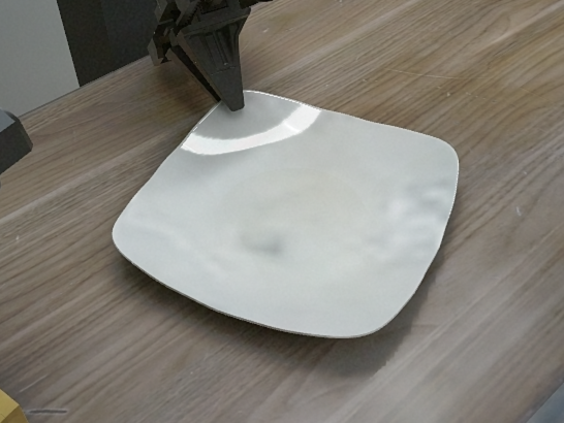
- Teleop here, how wide is the white plate so I can set the jaws (cm)?
- 21.2 cm
